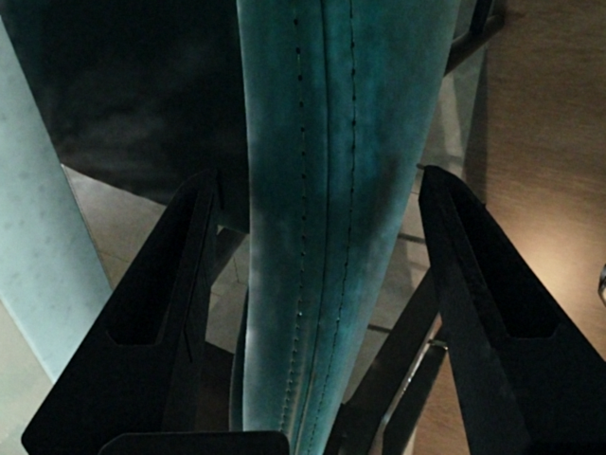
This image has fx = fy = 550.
Seen from the camera, of pixel (358, 440) and pixel (296, 27) the further one is pixel (358, 440).
Comparing pixel (123, 142) with pixel (29, 303), the nearer to the camera is pixel (29, 303).
Pixel (23, 131) lies at roughly 0.174 meters from the camera.
From where the picture was taken, pixel (257, 69) is about 0.101 meters away.
The depth at pixel (235, 386) is 0.359 meters.
distance from pixel (257, 69) to pixel (23, 131) is roughly 0.108 meters
